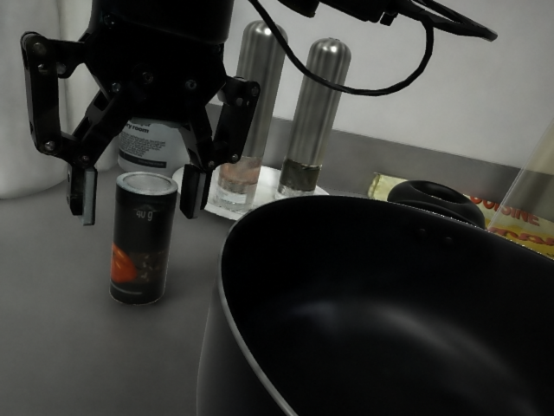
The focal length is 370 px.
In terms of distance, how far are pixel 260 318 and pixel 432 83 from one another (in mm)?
522

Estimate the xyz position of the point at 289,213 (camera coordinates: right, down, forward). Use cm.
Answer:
(0.9, 0.4, 25.4)

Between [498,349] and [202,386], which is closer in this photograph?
[202,386]

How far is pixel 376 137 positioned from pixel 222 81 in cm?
44.2

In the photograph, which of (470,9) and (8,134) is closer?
(8,134)

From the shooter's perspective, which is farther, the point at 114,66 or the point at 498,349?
the point at 498,349

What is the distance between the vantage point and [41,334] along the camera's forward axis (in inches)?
9.16

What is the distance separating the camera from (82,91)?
0.44 meters

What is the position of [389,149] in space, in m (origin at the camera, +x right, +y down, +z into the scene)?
(0.193, -0.100, 0.634)

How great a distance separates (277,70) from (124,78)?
23.6 centimetres

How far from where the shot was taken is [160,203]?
0.808 feet

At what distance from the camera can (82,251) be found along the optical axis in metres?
0.32

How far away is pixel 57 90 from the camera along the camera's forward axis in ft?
0.62

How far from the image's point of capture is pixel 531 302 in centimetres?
26.3

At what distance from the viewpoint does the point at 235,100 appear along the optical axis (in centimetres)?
25.0

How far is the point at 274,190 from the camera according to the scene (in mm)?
571

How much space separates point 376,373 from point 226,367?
176 mm
